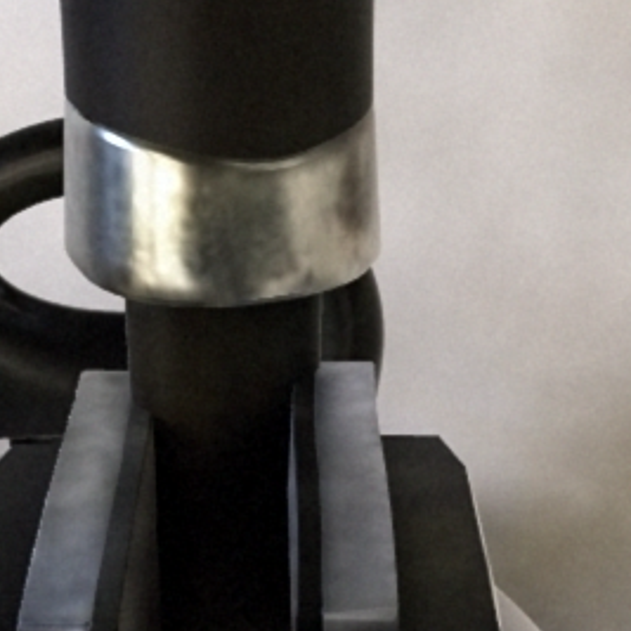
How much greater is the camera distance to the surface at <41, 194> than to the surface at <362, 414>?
0.117 m.

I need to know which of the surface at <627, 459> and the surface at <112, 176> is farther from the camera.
The surface at <627, 459>.

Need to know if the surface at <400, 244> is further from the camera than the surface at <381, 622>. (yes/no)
Yes.

